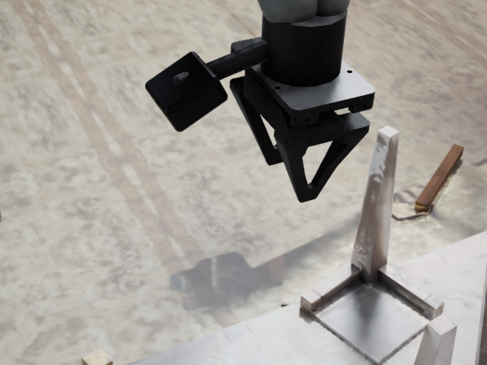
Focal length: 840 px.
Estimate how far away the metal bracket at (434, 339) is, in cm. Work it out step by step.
Real size ≈ 2.4 cm
Opposite edges: (422, 338), (454, 343)
Size in the image = √((454 - 422)² + (343 - 338)²) = 32 px
Distance = focal length × real size / size in the image = 840 × 2.4 / 32 = 63.0 cm
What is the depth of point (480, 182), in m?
2.50
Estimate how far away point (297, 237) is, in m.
2.28
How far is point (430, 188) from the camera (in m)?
2.40
